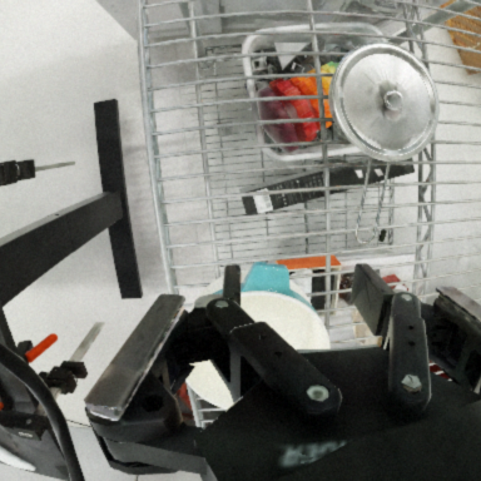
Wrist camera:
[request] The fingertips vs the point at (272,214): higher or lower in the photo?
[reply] Lower
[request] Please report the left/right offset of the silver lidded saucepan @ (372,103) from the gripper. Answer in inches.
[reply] Right by 2.9 in
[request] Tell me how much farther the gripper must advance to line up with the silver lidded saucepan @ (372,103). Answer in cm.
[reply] 9.1 cm
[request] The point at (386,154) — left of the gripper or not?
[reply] Nope
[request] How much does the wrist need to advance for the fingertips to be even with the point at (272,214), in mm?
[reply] 117 mm
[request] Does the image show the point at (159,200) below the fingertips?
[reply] Nope
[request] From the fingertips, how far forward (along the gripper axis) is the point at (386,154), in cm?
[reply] 8.9 cm
